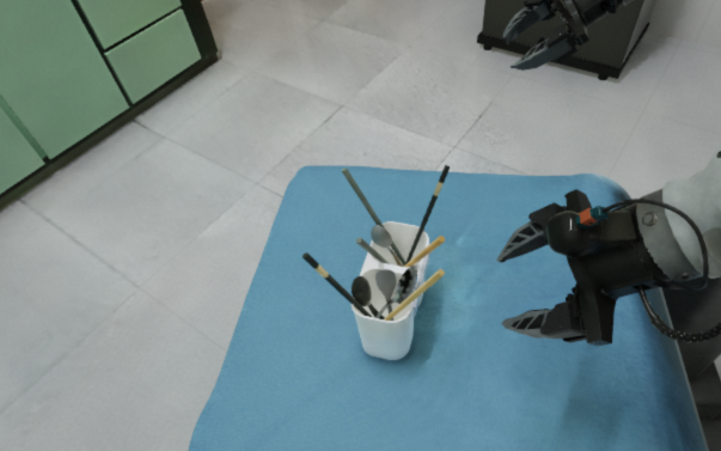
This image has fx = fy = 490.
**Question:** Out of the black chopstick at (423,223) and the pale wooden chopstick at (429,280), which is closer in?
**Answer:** The pale wooden chopstick

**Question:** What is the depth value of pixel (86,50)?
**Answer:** ~68.7 in

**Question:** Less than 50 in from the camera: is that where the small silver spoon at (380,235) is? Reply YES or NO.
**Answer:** YES

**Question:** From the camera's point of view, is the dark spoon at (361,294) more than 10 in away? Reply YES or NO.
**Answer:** YES

